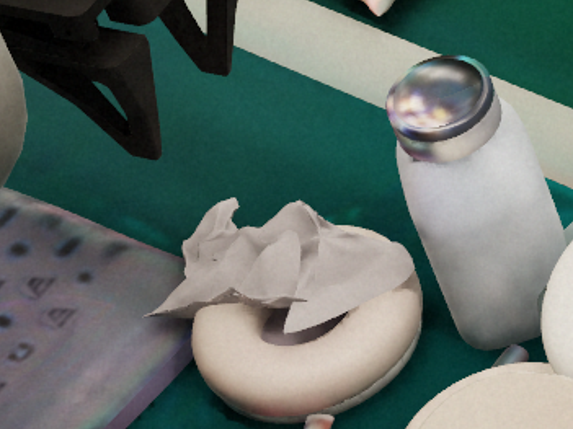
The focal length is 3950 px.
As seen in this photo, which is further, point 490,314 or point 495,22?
point 495,22

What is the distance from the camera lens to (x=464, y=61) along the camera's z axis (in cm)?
150.4

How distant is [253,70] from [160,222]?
0.318ft

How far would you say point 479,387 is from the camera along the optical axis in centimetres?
144.4

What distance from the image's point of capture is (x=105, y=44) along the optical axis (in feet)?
4.881

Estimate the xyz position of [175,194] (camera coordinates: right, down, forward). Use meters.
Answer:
(-0.048, -0.008, 1.690)

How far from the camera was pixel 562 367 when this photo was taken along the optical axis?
1.458 m

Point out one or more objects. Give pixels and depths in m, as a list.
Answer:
- crumpled white sheet (319, 252): 1.579 m
- white bottle (497, 191): 1.499 m

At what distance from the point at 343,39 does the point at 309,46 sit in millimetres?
16

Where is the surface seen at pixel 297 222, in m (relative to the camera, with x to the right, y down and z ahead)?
(0.005, 0.003, 1.603)

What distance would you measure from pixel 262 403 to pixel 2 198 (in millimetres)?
197

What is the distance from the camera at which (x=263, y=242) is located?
1.592m

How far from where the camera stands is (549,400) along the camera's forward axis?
56.61 inches

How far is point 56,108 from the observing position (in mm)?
1763

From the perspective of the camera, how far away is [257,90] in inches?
67.98

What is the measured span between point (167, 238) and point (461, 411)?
0.263m
